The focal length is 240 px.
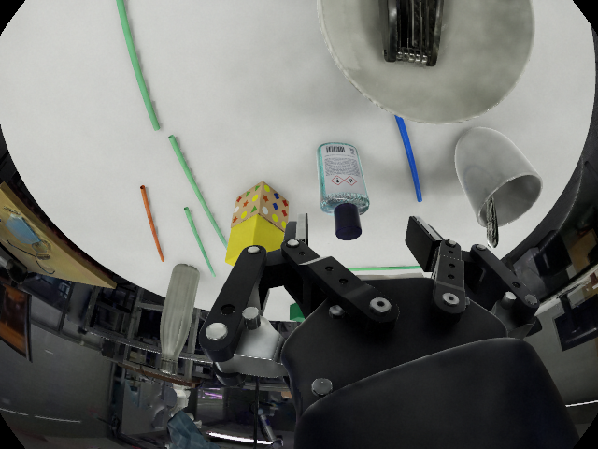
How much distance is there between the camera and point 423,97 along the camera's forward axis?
0.502 ft

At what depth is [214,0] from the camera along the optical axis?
0.440 ft

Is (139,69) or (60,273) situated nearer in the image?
(139,69)

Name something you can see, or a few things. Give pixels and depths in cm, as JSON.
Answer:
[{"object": "puzzle cube", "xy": [269, 207], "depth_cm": 30.0}, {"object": "blue stick", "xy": [419, 195], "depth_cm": 31.5}, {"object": "silver metal bottle", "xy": [177, 296], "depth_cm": 46.3}, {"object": "small teal bottle", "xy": [340, 179], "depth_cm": 22.3}, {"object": "white mug", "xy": [493, 153], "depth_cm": 18.1}, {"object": "green stick", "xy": [181, 162], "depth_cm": 27.3}]

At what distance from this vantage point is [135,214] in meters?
0.371

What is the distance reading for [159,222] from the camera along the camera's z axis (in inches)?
15.27

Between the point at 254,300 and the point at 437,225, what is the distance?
0.396m

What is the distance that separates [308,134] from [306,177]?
0.213ft

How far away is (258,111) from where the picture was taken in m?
0.231

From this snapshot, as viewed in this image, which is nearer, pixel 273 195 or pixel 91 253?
pixel 273 195

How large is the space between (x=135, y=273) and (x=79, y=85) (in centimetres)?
56.9

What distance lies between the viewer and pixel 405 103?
148mm

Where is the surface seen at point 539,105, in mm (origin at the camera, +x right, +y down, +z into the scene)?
(307, -152, 174)

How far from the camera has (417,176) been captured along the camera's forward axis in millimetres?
287

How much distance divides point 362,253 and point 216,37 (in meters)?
0.419

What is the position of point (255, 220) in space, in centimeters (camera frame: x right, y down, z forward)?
(-4.9, -0.5, 27.4)

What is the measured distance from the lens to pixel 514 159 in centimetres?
16.5

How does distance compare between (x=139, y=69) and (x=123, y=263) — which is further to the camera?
(x=123, y=263)
